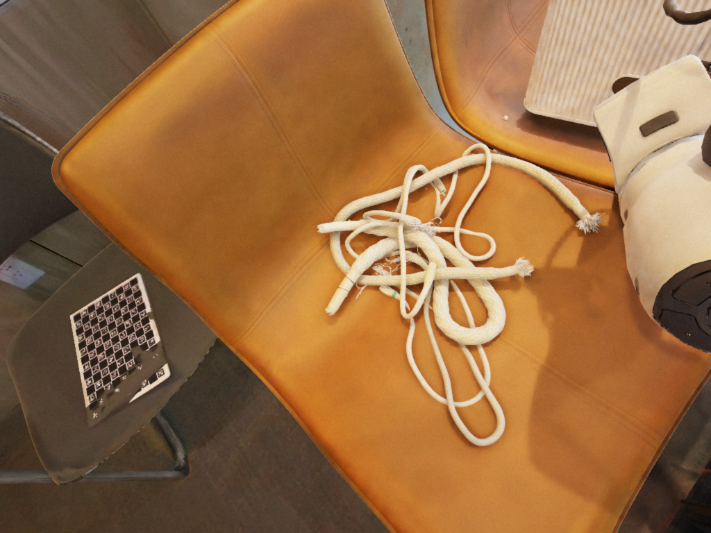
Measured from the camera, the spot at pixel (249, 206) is 39.0 cm away.
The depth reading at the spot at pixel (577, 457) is 34.4 cm.
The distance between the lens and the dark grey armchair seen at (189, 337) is 79.9 cm.
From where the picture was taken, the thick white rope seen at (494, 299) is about 41.9 cm away.
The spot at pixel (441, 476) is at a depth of 35.2 cm.
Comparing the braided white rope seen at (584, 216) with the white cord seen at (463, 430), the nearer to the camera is the white cord.
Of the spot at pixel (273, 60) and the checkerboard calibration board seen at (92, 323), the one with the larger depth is the checkerboard calibration board seen at (92, 323).
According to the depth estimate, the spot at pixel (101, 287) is 92.7 cm from the camera.
